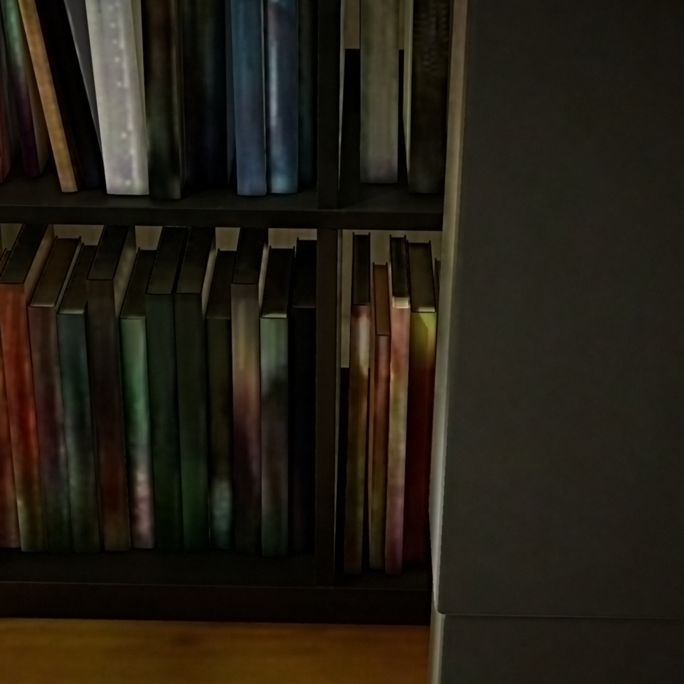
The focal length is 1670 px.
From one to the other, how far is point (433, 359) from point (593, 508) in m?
0.736

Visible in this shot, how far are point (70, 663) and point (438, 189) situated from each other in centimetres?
50.2

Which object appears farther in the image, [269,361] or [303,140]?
[269,361]

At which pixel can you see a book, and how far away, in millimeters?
(48, 403), 1393 millimeters

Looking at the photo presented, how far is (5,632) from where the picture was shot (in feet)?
4.689

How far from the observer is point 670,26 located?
1.772 feet

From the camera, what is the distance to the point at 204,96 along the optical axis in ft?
4.132

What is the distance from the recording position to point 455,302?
589 millimetres

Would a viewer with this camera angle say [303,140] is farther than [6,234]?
No

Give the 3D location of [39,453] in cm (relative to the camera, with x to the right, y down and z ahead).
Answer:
(-25.9, 9.6, 142.6)

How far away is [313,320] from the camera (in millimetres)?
1360

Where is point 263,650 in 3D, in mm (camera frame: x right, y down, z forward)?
(-67, 261, 1412)

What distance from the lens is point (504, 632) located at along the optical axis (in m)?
0.659

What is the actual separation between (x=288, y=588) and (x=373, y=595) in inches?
2.89

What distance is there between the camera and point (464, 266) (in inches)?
22.88

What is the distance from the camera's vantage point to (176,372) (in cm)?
139.2

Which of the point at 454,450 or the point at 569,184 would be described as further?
the point at 454,450

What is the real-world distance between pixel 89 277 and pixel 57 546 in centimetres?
26.0
